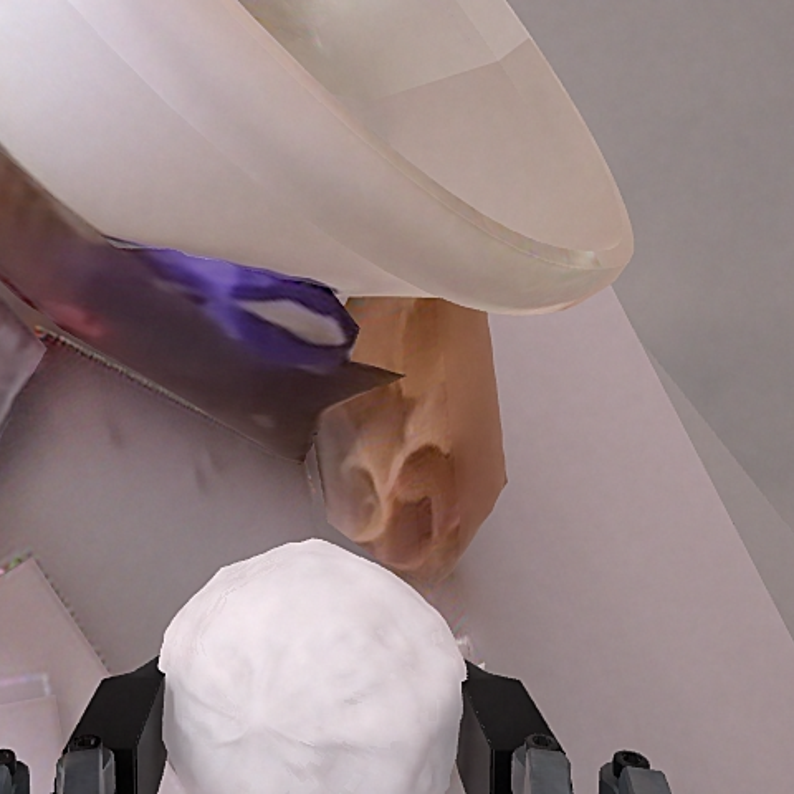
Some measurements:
To center the gripper on the purple bag at (250, 320), go left or right? Answer in a sentence.
For alignment with the purple bag at (250, 320), the direction of travel is left.

How far ahead of the fingertips is the purple bag at (250, 320), measured along the gripper's pointing direction (centimetres)? Answer in a sentence.
In the gripper's forward direction, the gap from the tips to the purple bag at (250, 320) measures 13.4 cm.

The purple bag at (250, 320): does the gripper go up or down in its camera picture to point straight at it? Answer in a sentence.
In the camera picture, the vertical way to aim at the purple bag at (250, 320) is up.

